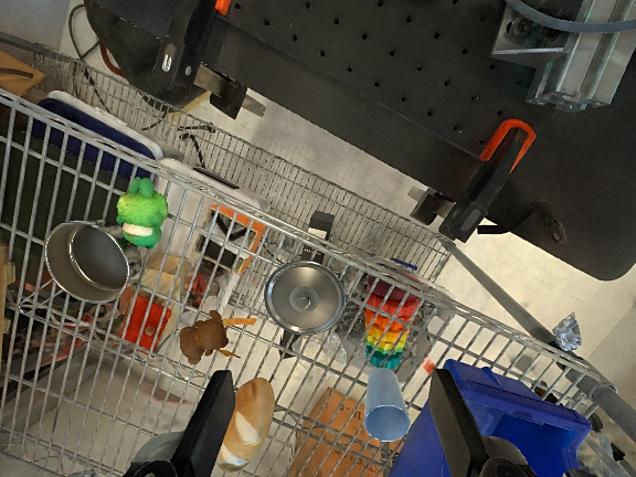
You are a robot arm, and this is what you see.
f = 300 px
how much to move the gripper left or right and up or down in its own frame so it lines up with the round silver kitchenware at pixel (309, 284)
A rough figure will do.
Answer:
You'd move 3 centimetres left and 7 centimetres down.
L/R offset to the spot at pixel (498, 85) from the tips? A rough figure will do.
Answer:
Best guess: 13 centimetres right.
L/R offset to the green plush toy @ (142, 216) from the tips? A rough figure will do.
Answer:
Best guess: 20 centimetres left.
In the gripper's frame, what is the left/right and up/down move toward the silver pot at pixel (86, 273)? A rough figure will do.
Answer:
It's 30 centimetres left and 6 centimetres down in the gripper's frame.
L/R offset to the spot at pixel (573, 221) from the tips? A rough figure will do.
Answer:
Best guess: 22 centimetres right.
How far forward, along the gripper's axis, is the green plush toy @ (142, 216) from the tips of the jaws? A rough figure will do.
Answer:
About 19 centimetres along the axis.
